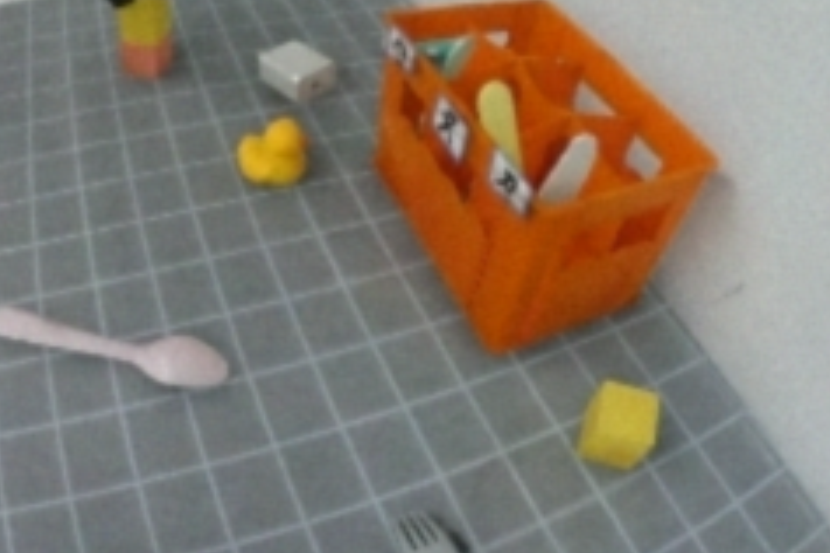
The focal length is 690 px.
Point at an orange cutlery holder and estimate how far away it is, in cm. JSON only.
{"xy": [527, 250], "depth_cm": 35.0}
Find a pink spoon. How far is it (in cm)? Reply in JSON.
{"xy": [180, 362], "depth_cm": 37.4}
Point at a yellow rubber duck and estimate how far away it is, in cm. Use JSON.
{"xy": [253, 152], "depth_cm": 49.4}
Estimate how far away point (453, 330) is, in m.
0.426
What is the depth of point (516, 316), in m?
0.390
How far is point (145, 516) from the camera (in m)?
0.317
